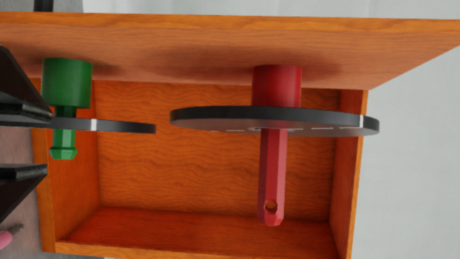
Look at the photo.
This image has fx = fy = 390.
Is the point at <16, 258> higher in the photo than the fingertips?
no
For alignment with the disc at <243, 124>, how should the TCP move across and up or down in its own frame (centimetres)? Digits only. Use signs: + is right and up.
9.2, 1.1
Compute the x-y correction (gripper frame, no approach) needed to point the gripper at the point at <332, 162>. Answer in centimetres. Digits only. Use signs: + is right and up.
19.2, -2.4
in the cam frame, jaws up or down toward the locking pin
down
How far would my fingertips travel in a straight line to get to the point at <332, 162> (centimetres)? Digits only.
39.6
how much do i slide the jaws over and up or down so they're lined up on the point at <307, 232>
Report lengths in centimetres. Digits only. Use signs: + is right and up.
15.9, -11.1
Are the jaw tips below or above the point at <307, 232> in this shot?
above
